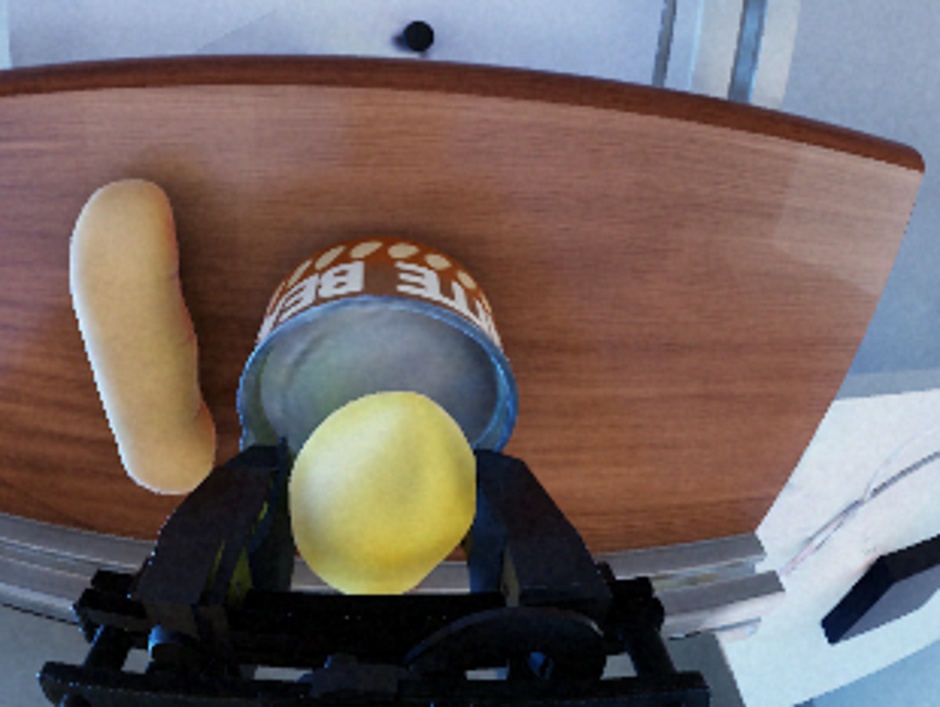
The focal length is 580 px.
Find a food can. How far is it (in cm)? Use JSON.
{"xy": [350, 262], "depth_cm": 13.4}
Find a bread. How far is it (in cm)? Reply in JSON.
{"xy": [141, 277], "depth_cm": 11.9}
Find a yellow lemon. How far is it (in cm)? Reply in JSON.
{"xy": [389, 459], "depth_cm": 9.9}
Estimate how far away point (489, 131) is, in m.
0.13
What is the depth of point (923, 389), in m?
0.27
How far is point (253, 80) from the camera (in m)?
0.13
